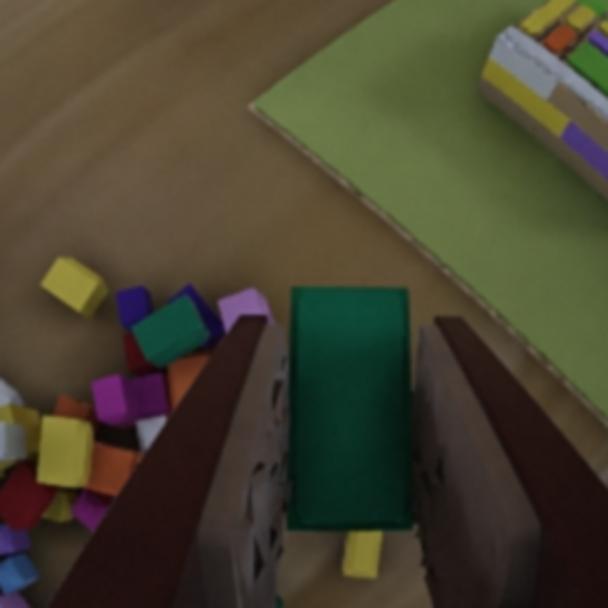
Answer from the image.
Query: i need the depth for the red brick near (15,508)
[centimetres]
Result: 12.4cm
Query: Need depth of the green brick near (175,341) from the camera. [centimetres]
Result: 13.2cm
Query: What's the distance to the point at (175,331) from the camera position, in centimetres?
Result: 13.2cm
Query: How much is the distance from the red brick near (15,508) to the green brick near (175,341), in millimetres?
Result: 62mm
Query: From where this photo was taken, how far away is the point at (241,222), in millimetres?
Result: 162mm
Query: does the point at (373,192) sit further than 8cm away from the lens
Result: yep
